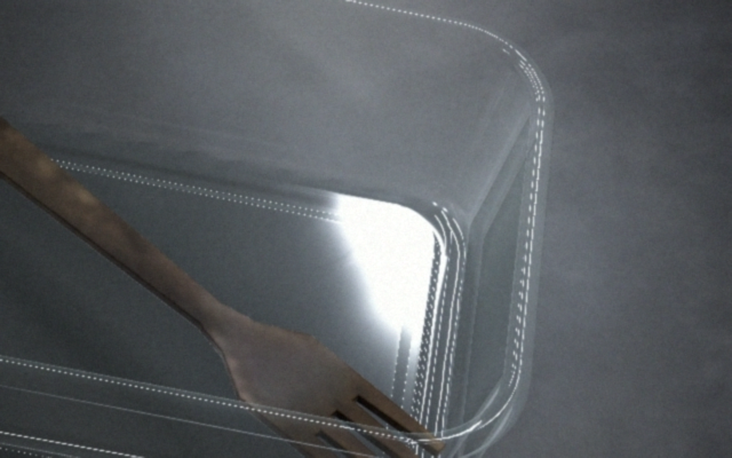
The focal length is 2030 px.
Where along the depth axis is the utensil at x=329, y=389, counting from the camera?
46.9 cm.

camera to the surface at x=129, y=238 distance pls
48.9 cm.

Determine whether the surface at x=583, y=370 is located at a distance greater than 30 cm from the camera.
Yes.

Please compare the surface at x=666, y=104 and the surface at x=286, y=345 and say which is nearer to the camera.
The surface at x=286, y=345.

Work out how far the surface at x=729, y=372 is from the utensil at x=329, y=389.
11.3 cm.

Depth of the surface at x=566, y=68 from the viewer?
57.9 cm.

